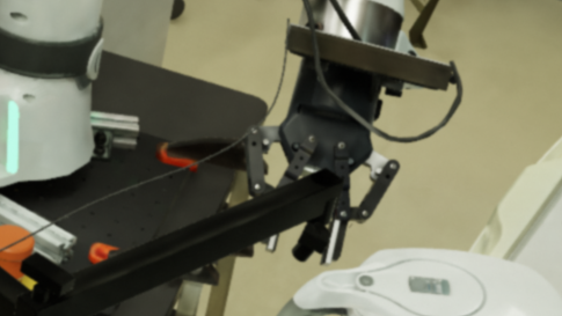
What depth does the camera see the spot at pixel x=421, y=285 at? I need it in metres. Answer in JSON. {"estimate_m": 1.69}
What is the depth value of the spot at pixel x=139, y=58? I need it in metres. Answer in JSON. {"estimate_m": 2.90}
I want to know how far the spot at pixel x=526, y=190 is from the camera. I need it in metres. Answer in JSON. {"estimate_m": 2.11}
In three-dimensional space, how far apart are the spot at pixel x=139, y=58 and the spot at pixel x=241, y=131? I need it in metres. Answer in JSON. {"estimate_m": 0.78}
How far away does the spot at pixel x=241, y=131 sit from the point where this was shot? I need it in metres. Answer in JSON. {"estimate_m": 2.15}
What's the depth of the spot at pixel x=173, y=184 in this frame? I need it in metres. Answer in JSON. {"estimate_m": 2.01}
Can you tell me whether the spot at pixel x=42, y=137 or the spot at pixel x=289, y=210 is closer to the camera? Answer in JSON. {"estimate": "spot at pixel x=289, y=210"}
